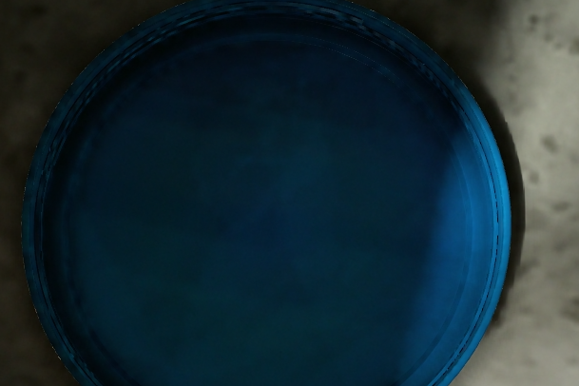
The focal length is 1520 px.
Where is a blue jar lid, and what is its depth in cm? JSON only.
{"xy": [274, 278], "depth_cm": 30.6}
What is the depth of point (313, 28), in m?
0.313
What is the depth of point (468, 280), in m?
0.304
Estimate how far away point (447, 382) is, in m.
0.287
